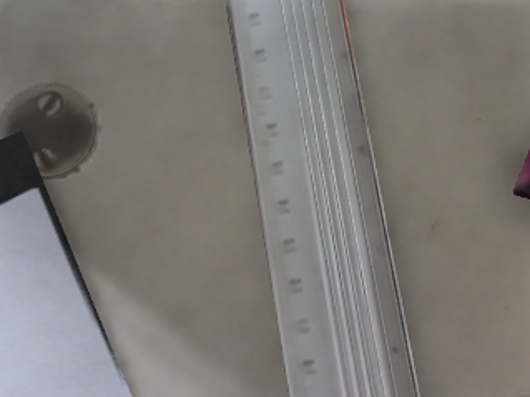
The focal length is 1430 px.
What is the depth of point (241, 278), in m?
0.342
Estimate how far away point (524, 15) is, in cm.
36.5
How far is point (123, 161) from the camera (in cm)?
35.0
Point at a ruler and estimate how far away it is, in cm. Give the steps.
Location: (296, 181)
Edge pixels: (272, 295), (395, 271)
Span in the image = √((395 − 272)² + (295 − 271)²) = 125 px
Actual span ≈ 3.0 cm
Distance = focal length × actual span / span in the image = 1430 × 3.0 / 125 = 34.3 cm
